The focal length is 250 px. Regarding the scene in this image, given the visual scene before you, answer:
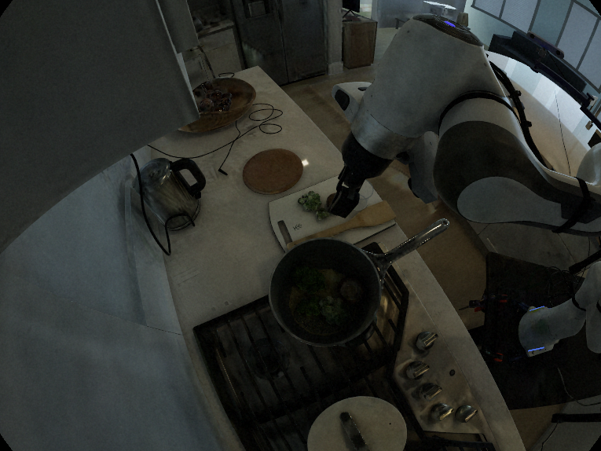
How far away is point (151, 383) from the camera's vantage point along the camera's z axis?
12.57 inches

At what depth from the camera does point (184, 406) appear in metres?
0.364

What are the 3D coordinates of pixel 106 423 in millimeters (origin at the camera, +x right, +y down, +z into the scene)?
(-241, 246, 175)

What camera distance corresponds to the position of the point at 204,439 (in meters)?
0.346

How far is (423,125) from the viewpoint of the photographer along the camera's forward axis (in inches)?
9.50

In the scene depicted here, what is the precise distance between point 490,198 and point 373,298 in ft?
1.102

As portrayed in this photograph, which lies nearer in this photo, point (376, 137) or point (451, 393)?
point (376, 137)

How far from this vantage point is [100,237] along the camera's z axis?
0.402 metres

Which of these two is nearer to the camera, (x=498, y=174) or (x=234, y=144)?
(x=498, y=174)

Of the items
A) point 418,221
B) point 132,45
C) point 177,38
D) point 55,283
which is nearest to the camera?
point 132,45

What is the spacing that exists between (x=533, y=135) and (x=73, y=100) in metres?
1.556

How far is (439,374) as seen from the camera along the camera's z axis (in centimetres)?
44.9

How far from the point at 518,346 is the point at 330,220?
2.720ft

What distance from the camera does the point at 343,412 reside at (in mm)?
390

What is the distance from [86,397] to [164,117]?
12.86 inches

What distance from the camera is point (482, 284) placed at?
142.0cm

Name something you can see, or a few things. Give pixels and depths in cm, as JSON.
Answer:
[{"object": "wooden spatula", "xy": [366, 217], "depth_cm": 64.9}, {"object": "hob grate", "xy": [203, 341], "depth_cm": 49.1}, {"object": "round brown trivet", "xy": [280, 168], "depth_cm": 76.8}, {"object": "dark grey pot", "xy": [298, 254], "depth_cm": 50.0}]

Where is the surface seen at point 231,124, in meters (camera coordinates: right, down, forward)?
(-0.271, -0.396, 0.910)
